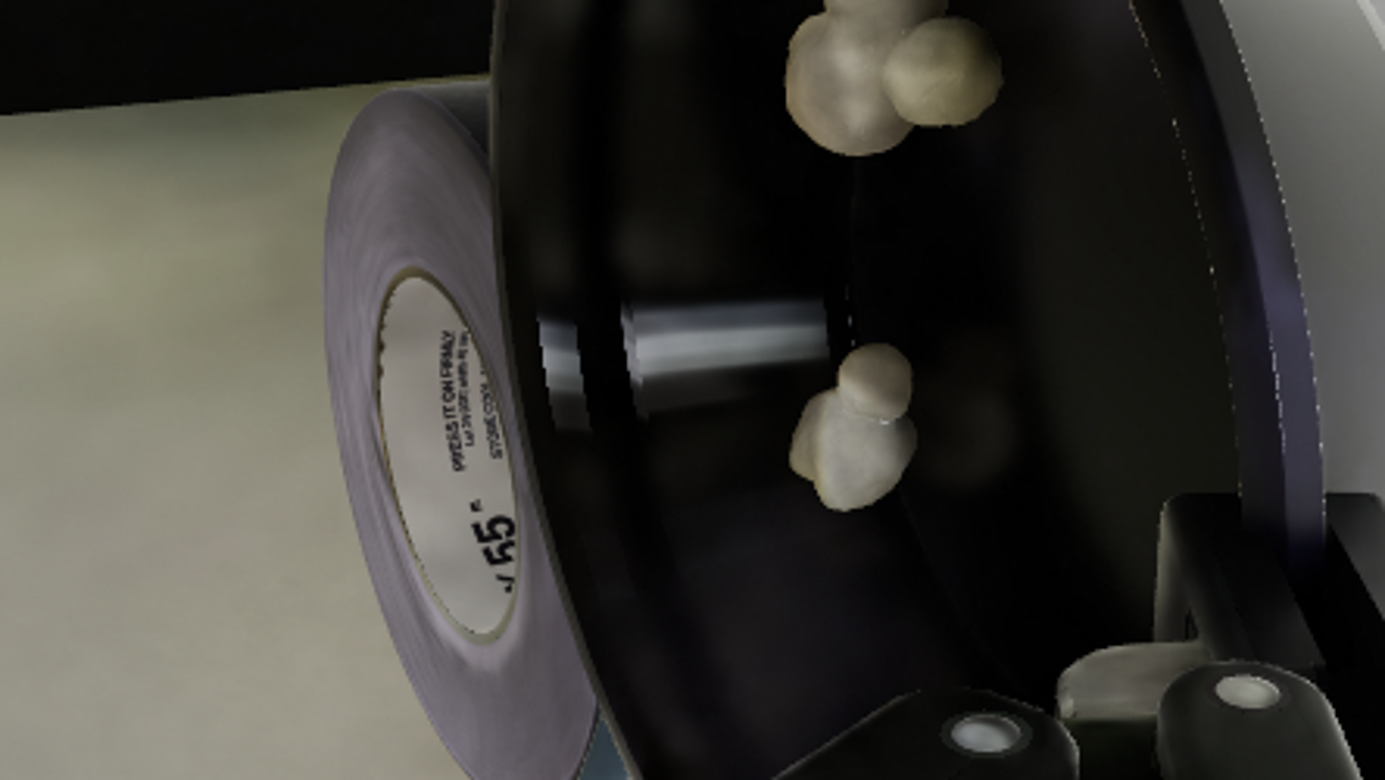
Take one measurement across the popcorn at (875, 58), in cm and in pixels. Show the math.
True size ≈ 2.7 cm
Opposite edges: (794, 118), (948, 4)
Size in the image = sqrt((948 - 794)^2 + (118 - 4)^2) = 192 px
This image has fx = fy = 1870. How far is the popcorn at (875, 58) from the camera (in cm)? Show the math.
Depth = focal length * true size / size in the image = 1870 * 2.7 / 192 = 26.3 cm
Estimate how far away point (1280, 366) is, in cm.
15.3
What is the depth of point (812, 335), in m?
0.310
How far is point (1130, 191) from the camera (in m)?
0.244
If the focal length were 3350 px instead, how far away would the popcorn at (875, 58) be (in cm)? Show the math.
Depth = focal length * true size / size in the image = 3350 * 2.7 / 192 = 47.1 cm
